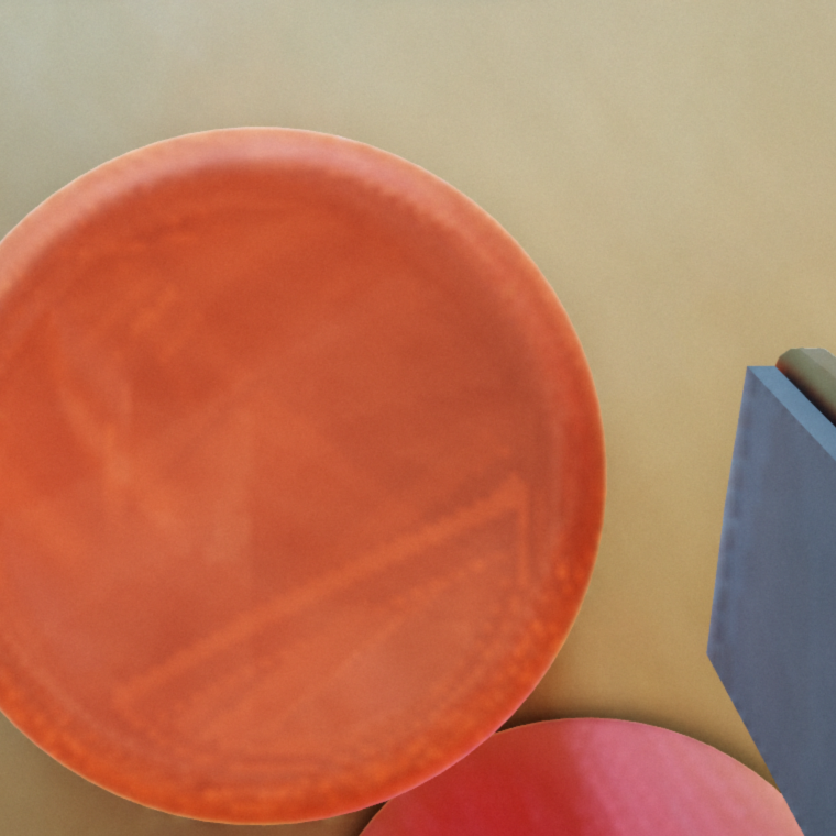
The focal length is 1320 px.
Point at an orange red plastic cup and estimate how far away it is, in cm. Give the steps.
Pixel: (256, 563)
Endpoints: (258, 126), (258, 824)
Apparent size = 824 - 126 = 698 px
Physical size ~ 5.4 cm
Distance from the camera = focal length * physical size / apparent size = 1320 * 5.4 / 698 = 10.2 cm
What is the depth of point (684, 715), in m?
0.180
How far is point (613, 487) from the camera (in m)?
0.182
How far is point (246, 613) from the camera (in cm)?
10.2
